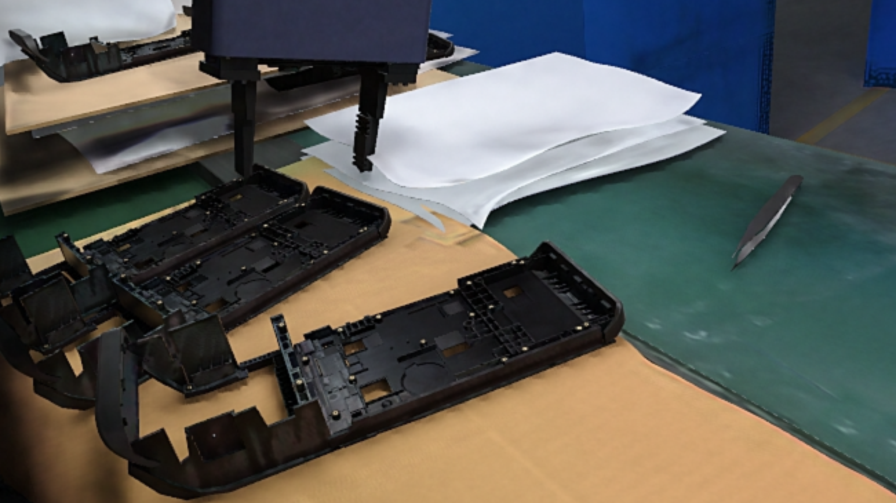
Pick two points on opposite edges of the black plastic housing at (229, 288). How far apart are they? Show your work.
Physical size ≈ 20.9 cm
Opposite edges: (8, 362), (388, 236)
Size in pixels = √((388 − 8)² + (362 − 236)²) = 400 px
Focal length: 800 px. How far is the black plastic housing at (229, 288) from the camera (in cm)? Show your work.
Distance = focal length × physical size ÷ size in pixels = 800 × 20.9 ÷ 400 = 41.8 cm
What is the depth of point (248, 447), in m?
0.31
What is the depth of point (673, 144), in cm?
56.8
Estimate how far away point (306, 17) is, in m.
0.48
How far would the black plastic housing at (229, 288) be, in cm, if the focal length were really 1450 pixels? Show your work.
Distance = focal length × physical size ÷ size in pixels = 1450 × 20.9 ÷ 400 = 75.8 cm
